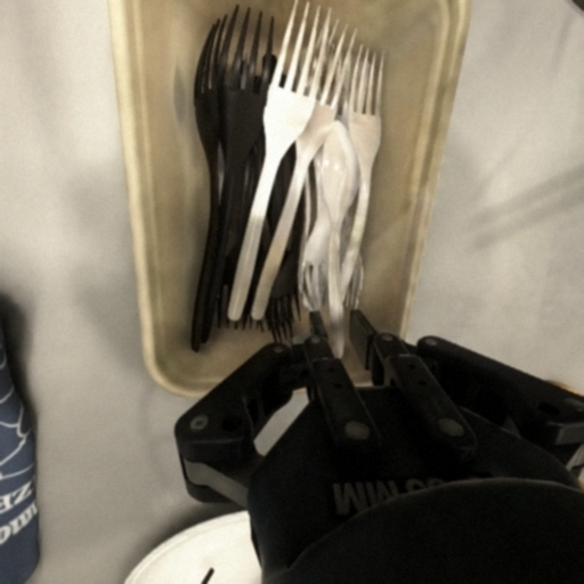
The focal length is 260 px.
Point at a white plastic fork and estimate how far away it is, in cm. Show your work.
Location: (321, 242)
Opposite edges: (315, 289), (320, 147)
Apparent size = √((320 - 315)² + (289 - 147)²) = 142 px
Actual size ≈ 8.8 cm
Depth = focal length · actual size / apparent size = 260 · 8.8 / 142 = 16.1 cm
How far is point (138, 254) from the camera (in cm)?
12.1
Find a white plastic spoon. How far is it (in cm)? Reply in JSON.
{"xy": [339, 148], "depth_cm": 14.7}
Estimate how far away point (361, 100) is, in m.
0.15
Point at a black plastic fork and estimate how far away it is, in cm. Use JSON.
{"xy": [238, 128], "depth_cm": 14.1}
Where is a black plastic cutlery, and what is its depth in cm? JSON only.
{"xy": [211, 131], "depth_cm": 13.7}
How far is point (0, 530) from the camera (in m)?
0.19
